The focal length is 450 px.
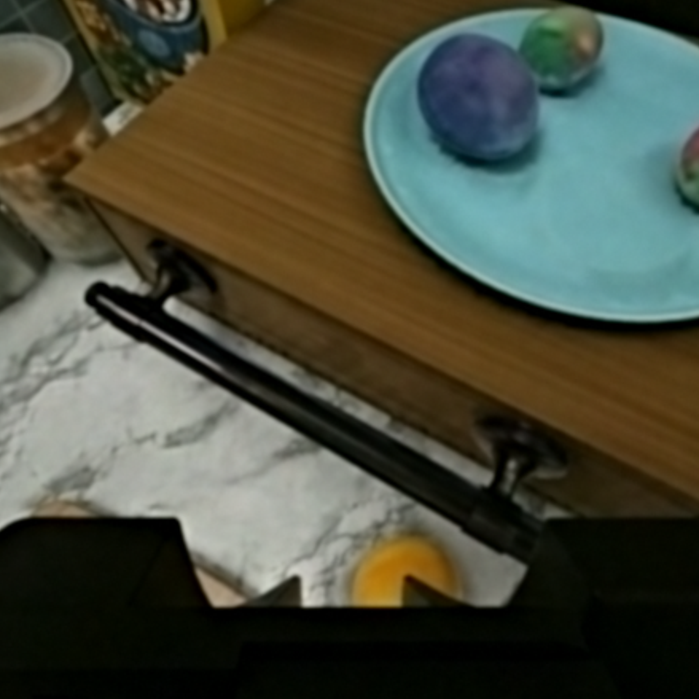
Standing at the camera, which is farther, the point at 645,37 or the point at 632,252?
the point at 645,37

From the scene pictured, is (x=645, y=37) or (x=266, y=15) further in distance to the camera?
(x=266, y=15)

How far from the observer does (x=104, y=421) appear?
0.33 meters

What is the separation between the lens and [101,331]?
36.2 centimetres

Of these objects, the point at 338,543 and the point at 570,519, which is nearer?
the point at 570,519

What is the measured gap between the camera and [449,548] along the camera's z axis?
0.975 ft

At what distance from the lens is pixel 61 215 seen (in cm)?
32.4

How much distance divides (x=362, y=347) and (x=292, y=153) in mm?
134

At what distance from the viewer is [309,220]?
0.26m

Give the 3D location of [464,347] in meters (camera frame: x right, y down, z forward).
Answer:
(0.056, -0.003, 0.223)

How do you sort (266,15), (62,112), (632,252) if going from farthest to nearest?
1. (266,15)
2. (62,112)
3. (632,252)

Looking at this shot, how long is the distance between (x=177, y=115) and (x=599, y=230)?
0.28 meters

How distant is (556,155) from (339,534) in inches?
10.83

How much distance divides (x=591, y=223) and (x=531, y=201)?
0.115 ft

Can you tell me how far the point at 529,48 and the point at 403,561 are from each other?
31.4cm

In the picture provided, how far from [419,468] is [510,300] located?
0.321 feet

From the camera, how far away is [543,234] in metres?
0.24

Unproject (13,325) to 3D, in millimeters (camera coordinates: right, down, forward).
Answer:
(-272, -23, 366)

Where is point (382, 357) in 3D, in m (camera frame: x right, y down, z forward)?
(0.018, 0.002, 0.246)

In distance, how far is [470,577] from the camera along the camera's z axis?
0.954 feet

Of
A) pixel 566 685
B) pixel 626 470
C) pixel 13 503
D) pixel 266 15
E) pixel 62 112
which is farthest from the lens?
pixel 266 15

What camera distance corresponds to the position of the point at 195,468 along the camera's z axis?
319 mm

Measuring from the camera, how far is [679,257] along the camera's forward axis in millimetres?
236
